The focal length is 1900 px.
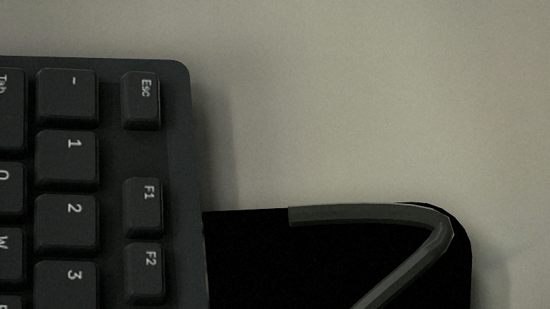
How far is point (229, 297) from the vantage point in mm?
513

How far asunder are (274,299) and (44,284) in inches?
2.46

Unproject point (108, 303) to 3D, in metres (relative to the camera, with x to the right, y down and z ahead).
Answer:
(-0.044, 0.040, 0.506)

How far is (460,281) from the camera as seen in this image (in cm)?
52.0

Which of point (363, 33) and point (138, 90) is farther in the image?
point (363, 33)

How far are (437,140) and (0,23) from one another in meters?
0.133

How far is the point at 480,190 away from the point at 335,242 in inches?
1.99

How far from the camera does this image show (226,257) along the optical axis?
0.519 metres

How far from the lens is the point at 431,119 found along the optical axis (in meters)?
0.556

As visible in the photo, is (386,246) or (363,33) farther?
(363,33)

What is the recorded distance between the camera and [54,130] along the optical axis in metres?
0.522

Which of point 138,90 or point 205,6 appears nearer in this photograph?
point 138,90

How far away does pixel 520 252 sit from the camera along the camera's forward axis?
1.768 ft

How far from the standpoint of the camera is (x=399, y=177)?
1.795 feet

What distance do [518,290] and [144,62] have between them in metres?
0.124

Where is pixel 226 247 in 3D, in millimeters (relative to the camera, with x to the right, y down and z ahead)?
(-13, 25, 520)

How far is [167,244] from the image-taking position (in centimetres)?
51.8

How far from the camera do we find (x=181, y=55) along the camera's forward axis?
56.0 centimetres

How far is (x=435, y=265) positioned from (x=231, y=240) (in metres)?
0.056

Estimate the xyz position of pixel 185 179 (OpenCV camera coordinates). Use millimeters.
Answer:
(-25, 7, 528)

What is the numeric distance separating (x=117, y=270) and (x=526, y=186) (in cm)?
12.3
